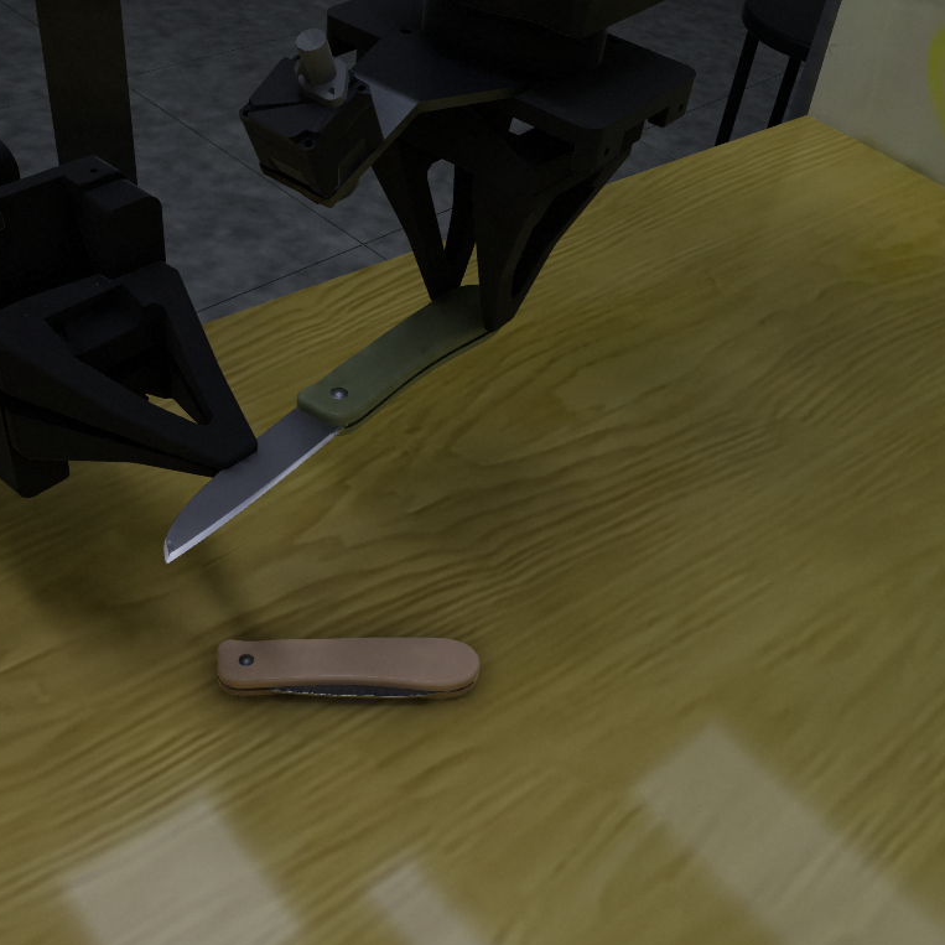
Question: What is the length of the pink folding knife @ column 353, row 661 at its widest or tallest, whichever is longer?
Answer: It measures roughly 3.9 in.

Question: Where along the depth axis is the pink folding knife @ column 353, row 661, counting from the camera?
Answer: Roughly 16.8 in.

